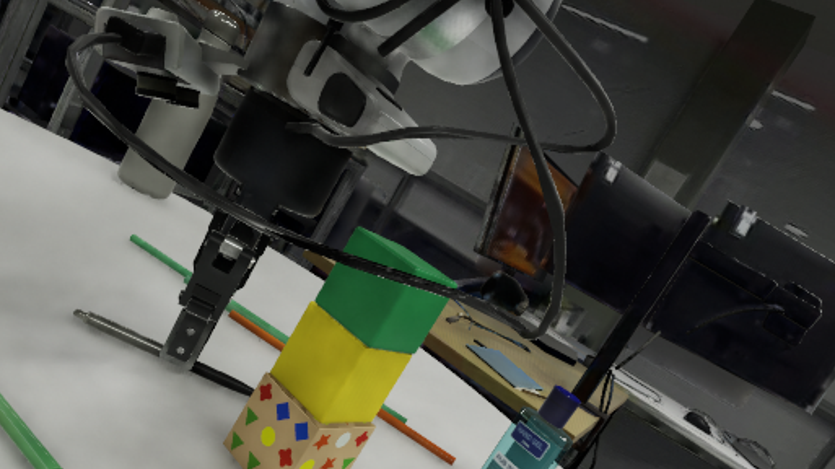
> Please estimate how far the yellow cube at pixel (365,381) lies from the orange stick at pixel (446,460).
Approximately 22 cm.
> Does a 3 cm opening suffice to grasp the yellow cube at pixel (365,381) across its width?
no
> i need the depth for the yellow cube at pixel (365,381)
33 cm, roughly.
> How far is the patterned cube at pixel (277,419) from where the picture was taken?
The camera is 34 cm from the patterned cube at pixel (277,419).
